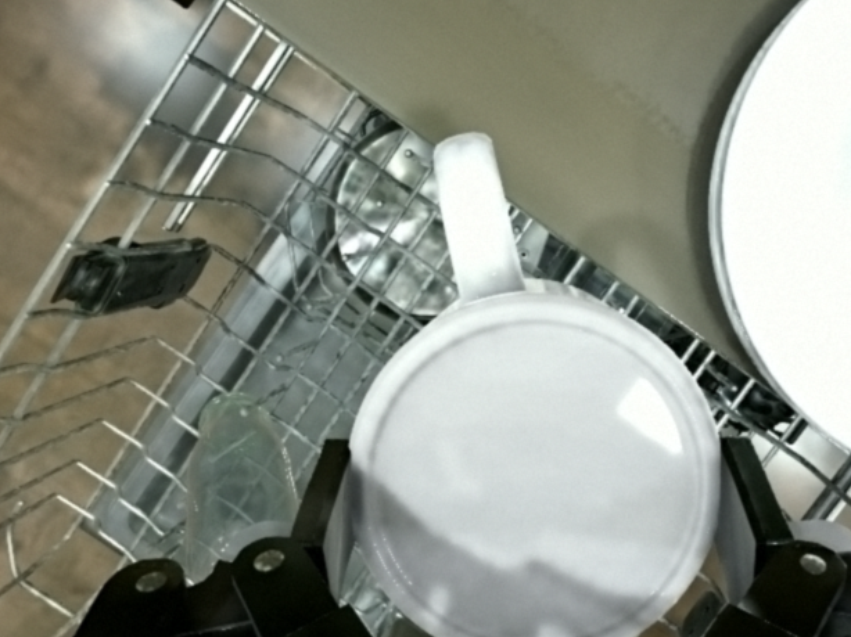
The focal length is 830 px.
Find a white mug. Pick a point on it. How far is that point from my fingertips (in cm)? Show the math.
Where the fingertips would meet: at (534, 446), depth ≈ 19.9 cm
White mug: at (555, 425), depth ≈ 17.7 cm
Forward = object depth - fingertip depth = 17.7 - 19.9 = -2.2 cm
Right of the fingertips ≈ 0.4 cm
Down from the fingertips ≈ -0.8 cm
Total distance = √(forward² + right² + down²) = √((-2.2)² + 0.4² + (-0.8)²) = 2.4 cm
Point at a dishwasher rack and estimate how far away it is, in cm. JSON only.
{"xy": [108, 288], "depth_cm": 50.9}
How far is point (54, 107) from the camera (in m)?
1.22
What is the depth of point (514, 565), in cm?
17.9
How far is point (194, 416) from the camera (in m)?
1.04
